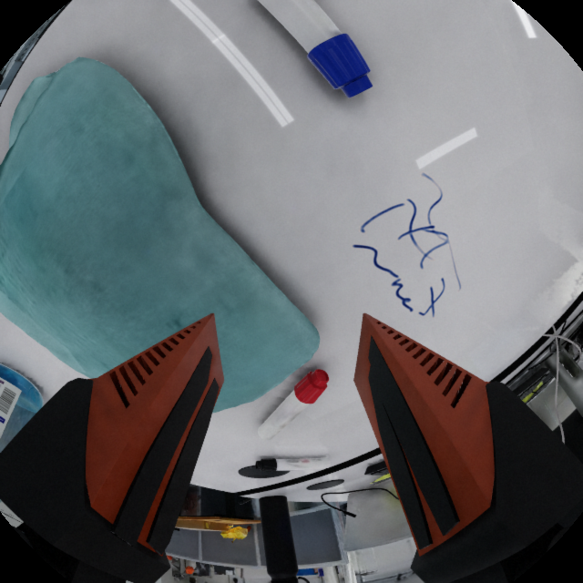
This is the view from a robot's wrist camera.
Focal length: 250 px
Q: Is the robot's tool lined up with the red-capped marker at [318, 384], allowing 2 inches of error?
A: No.
Q: Is the robot's tool lined up with the blue-capped marker at [323, 45], allowing 2 inches of error?
A: No.
Q: The distance from the gripper fingertips to pixel [404, 147] is what in inches? Roughly is fine.
A: 5 inches.
Q: How far apart are the jaw tips and the black-capped marker at [270, 463] in inches? Roughly is fine.
A: 12 inches.
